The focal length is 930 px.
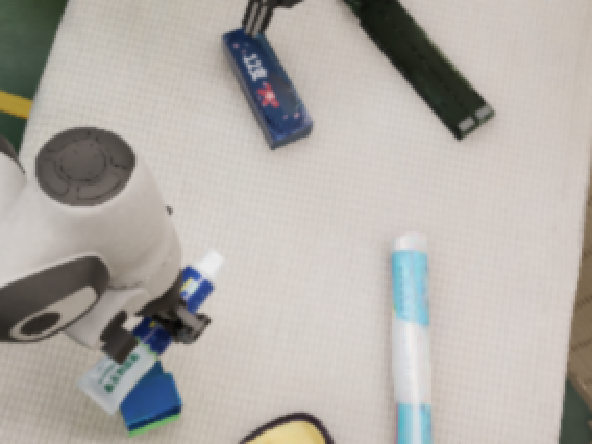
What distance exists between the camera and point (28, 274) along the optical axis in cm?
65.5

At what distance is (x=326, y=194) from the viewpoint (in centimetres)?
121.9

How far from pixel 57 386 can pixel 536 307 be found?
23.95 inches

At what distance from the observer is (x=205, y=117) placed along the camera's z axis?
4.027 ft

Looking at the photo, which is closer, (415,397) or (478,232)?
(415,397)

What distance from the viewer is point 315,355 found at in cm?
114.6

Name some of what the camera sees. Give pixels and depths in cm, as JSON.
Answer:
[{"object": "dark blue box", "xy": [288, 117], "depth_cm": 120.5}, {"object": "long flat black bar", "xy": [459, 109], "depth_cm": 127.4}]

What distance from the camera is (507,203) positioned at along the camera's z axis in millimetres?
1253

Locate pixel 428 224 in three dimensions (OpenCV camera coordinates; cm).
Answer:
(17.1, 0.3, 122.6)

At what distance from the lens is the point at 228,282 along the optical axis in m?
1.160

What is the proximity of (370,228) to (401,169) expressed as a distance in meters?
0.095

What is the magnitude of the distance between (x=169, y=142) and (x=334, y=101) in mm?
231

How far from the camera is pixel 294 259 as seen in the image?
118.3 centimetres

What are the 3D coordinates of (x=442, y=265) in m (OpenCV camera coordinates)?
(0.188, 0.056, 1.209)

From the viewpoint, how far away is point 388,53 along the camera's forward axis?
128.6 cm

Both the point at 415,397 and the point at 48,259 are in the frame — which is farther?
the point at 415,397

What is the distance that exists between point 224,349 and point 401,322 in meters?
0.218

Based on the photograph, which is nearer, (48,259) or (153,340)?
(48,259)
